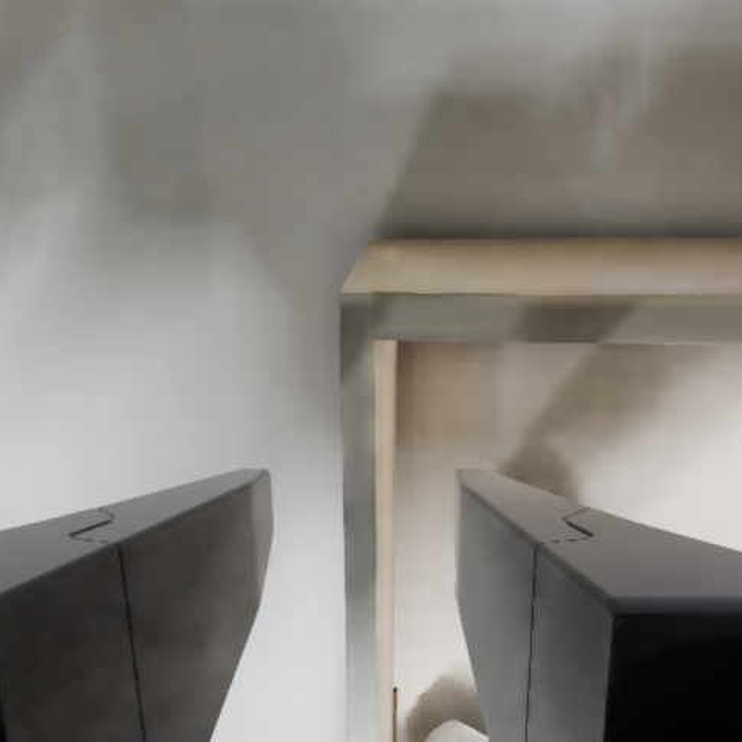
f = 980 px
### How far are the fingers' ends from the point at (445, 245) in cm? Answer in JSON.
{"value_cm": 4.3}

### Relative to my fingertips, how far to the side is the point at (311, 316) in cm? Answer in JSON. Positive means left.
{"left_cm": 1.0}

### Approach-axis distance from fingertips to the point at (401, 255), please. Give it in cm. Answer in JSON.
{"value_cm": 2.5}

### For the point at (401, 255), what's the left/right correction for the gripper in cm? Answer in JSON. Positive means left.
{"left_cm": -0.5}

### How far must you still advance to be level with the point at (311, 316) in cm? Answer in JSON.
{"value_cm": 3.6}

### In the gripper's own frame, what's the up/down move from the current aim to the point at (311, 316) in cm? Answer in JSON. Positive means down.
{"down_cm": -1.4}

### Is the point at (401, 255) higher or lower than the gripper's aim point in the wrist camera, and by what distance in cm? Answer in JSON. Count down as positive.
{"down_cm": -2.8}

